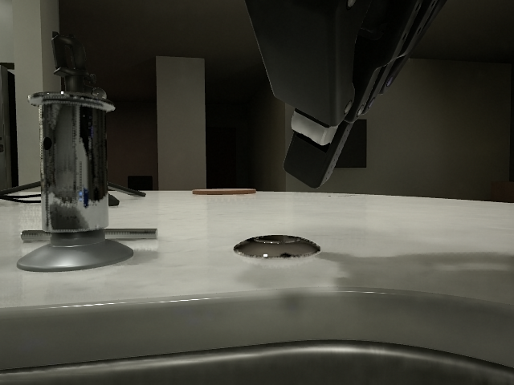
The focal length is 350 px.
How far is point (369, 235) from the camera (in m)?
0.237
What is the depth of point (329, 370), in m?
0.121
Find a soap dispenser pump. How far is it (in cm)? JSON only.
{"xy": [79, 251], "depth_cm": 15.9}
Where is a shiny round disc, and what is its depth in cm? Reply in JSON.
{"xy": [289, 240], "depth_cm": 18.3}
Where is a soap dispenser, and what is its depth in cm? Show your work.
Position in the image: (87, 209)
Endpoints: (71, 91), (71, 232)
Size in the image = 232 - 91 = 141 px
True size ≈ 6.3 cm
Depth = focal length * true size / size in the image = 350 * 6.3 / 141 = 15.6 cm
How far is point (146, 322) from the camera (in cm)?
11.3
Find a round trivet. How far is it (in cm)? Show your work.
Position in the image: (201, 192)
Endpoints: (192, 191), (256, 191)
Size in the image = 256 - 192 = 64 px
True size ≈ 16.8 cm
Depth = focal length * true size / size in the image = 350 * 16.8 / 64 = 91.9 cm
